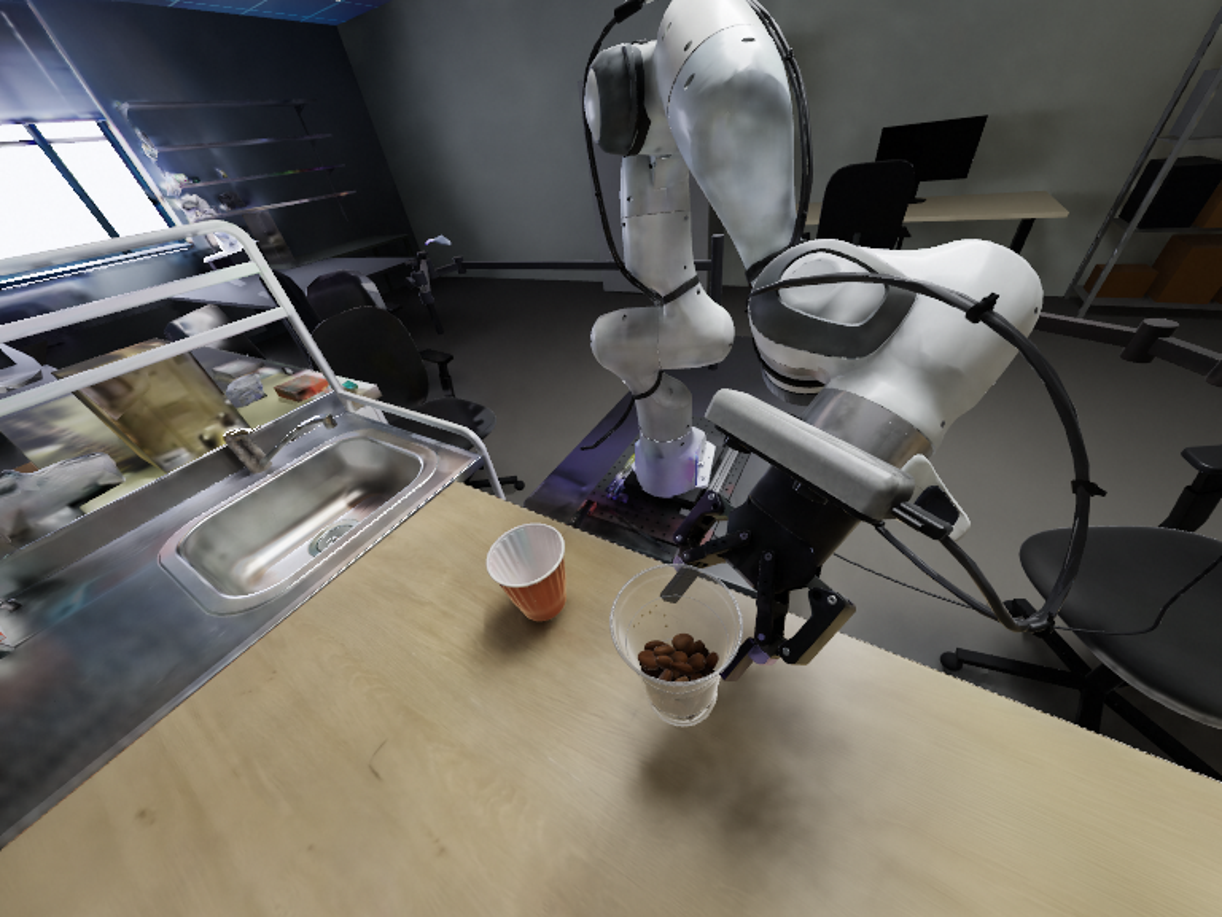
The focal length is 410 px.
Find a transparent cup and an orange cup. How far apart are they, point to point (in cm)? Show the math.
Transparent cup: at (702, 594), depth ≈ 35.0 cm
Orange cup: at (540, 586), depth ≈ 49.7 cm
Offset in the image plane ≈ 16.8 cm
Depth offset = 49.7 - 35.0 = 14.7 cm
Distance = sqrt(offset in the image plane^2 + depth offset^2) = sqrt(16.8^2 + 14.7^2) = 22.3 cm
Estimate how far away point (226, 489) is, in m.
0.919
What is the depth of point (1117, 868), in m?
0.331
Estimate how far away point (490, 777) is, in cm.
43.0
